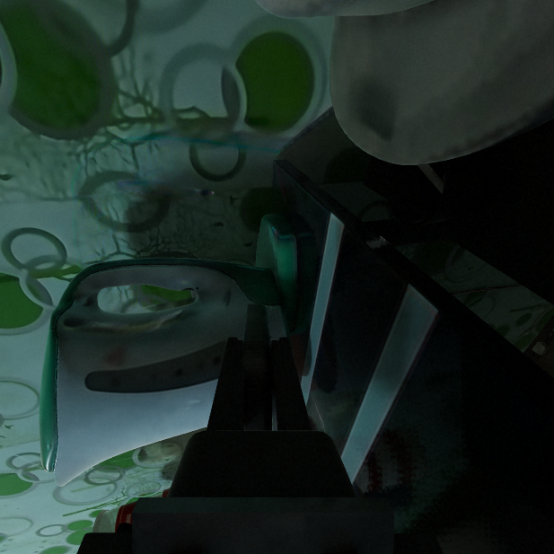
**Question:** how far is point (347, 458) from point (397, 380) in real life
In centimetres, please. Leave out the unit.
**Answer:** 12.7

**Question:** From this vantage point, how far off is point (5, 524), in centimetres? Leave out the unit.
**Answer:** 65.9

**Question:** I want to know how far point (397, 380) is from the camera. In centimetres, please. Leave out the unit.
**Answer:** 19.0

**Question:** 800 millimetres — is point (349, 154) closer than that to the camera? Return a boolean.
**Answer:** true

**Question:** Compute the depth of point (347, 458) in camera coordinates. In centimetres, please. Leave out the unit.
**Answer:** 27.3

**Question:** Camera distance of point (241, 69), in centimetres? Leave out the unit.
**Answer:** 29.8

